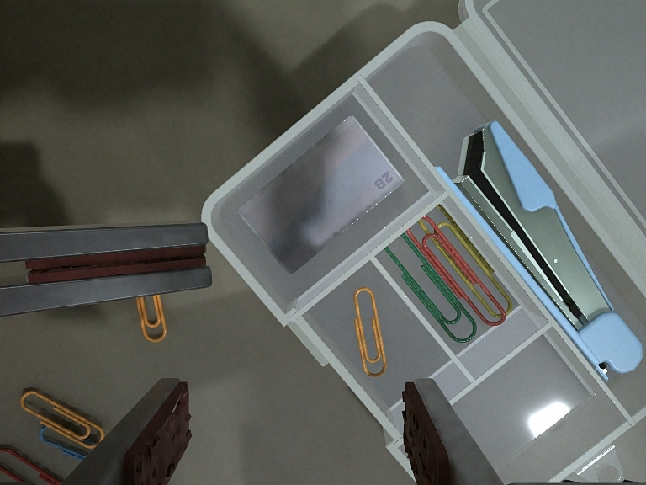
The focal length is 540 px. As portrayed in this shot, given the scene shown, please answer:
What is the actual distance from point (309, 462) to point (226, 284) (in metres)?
0.07

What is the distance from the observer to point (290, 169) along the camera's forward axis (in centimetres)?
17.7

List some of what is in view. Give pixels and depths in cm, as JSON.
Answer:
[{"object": "red paper clip", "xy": [453, 287], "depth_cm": 18.9}, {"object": "orange paper clip", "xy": [76, 414], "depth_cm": 19.3}, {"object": "eraser", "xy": [336, 167], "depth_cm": 17.7}, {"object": "blue paper clip", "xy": [80, 455], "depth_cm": 19.5}]

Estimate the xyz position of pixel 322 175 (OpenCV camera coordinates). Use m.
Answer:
(0.000, -0.022, 0.177)

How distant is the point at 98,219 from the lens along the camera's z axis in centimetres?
18.9

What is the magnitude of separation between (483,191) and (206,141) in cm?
9.5

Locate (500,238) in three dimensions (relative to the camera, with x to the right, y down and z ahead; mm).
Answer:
(59, -1, 177)

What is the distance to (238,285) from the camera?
192 millimetres

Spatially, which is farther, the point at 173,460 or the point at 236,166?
the point at 236,166

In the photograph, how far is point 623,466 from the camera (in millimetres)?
201

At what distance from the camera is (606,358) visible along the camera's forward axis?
17.4 centimetres

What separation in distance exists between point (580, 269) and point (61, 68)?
186 mm

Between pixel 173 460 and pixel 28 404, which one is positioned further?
pixel 28 404

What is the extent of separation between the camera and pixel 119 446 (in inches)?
4.00

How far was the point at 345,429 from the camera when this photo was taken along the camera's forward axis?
0.20m

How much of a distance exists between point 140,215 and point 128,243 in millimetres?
67

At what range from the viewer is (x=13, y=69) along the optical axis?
7.23 inches

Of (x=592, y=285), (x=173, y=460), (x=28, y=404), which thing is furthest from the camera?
(x=28, y=404)
